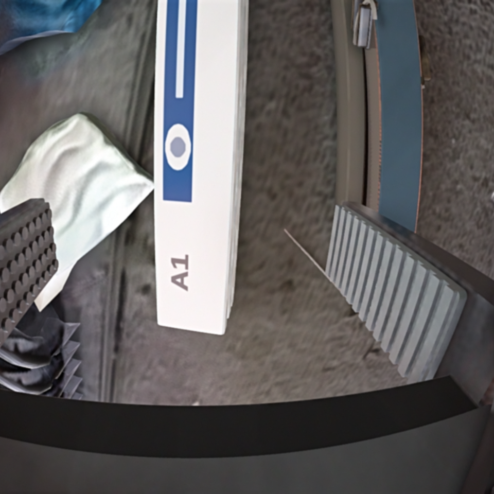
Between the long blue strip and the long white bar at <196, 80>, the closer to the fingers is the long white bar.
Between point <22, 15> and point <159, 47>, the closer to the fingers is point <159, 47>.
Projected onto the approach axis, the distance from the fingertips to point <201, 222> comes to 0.030 meters.
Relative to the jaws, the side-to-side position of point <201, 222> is 0.003 meters to the right.
